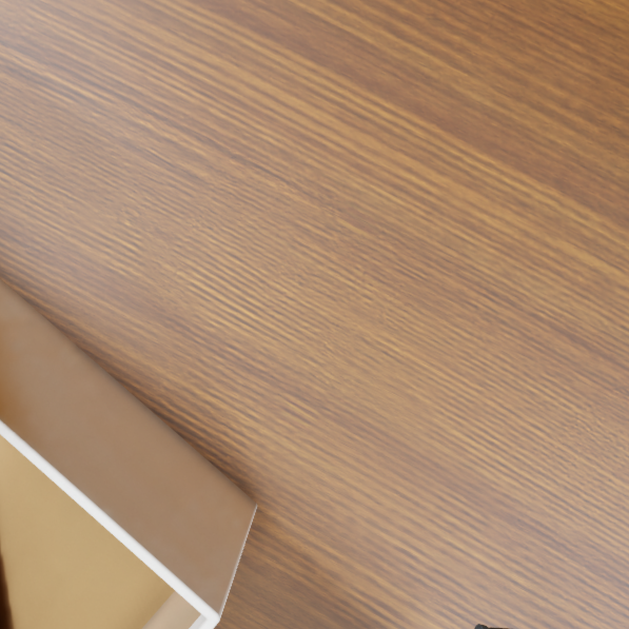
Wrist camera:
| sensor-to-pixel (496,24) distance | 27.8 centimeters. |
| pixel (37,179) z-depth | 28.2 centimeters. |
| pixel (613,510) depth value | 27.7 centimeters. |
| pixel (18,231) range from camera | 28.2 centimeters. |
